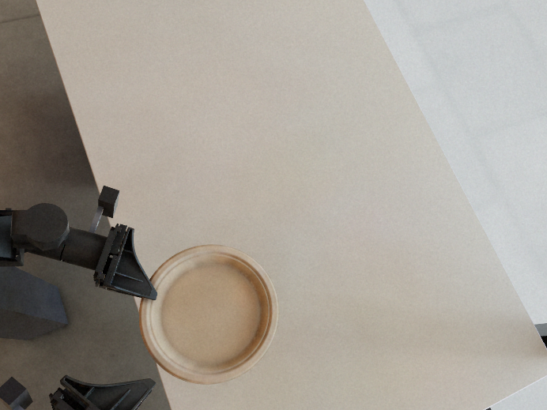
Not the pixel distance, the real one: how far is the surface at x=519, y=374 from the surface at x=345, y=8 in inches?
The vector from the surface at x=519, y=374 to the surface at x=345, y=8 has a length of 39.1in.
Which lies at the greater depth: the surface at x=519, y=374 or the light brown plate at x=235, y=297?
Seen from the camera, of the surface at x=519, y=374 and the light brown plate at x=235, y=297 the further one is the surface at x=519, y=374.
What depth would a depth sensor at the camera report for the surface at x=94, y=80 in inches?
The estimated depth of the surface at x=94, y=80 from the camera is 41.0in.
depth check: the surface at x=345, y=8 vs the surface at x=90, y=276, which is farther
Of the pair the surface at x=345, y=8 and the surface at x=90, y=276, the one farther out is the surface at x=90, y=276.
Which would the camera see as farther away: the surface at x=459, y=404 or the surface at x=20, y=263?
Out of the surface at x=459, y=404 and the surface at x=20, y=263, the one further from the camera is the surface at x=459, y=404.
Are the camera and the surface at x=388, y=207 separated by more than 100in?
nope
